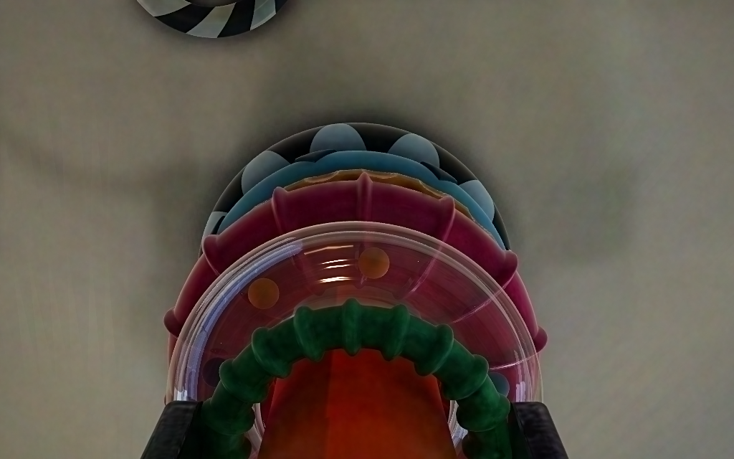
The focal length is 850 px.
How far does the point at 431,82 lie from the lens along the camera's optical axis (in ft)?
0.919

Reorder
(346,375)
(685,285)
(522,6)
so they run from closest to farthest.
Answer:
(346,375), (522,6), (685,285)

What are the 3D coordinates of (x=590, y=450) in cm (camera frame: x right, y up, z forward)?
(8.4, -8.2, 31.7)

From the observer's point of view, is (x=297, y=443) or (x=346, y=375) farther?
(x=346, y=375)

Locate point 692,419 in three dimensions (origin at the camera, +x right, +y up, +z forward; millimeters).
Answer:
(121, -70, 313)

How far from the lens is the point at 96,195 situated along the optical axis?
0.290 metres

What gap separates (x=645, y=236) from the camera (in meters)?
0.294

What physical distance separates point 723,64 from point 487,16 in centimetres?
8.0

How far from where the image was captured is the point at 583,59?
0.278 metres

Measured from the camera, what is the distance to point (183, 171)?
288 mm

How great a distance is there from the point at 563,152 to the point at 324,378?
15.5 cm

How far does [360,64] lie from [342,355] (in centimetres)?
13.3

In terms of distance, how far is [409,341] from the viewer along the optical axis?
6.23 inches

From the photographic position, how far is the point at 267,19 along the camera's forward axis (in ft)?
0.881

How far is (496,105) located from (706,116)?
7.1cm

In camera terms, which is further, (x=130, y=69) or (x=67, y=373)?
(x=67, y=373)

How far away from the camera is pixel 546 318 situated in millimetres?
303
